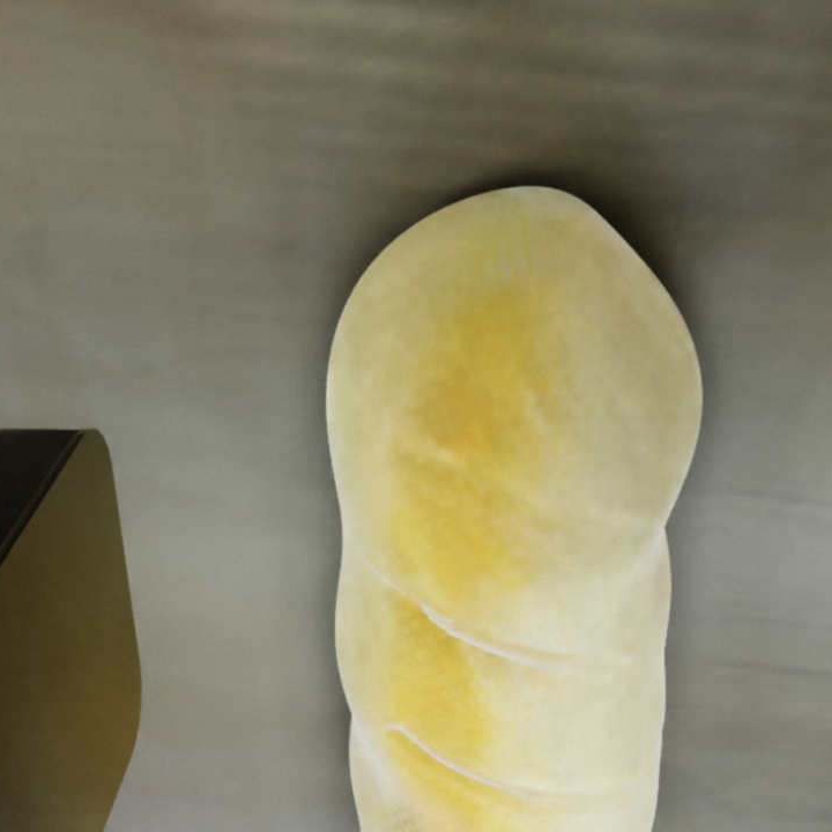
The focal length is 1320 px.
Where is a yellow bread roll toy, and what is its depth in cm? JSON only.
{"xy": [467, 433], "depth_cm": 9.4}
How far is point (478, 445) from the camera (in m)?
0.094
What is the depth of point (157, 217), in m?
0.108
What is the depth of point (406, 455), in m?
0.097
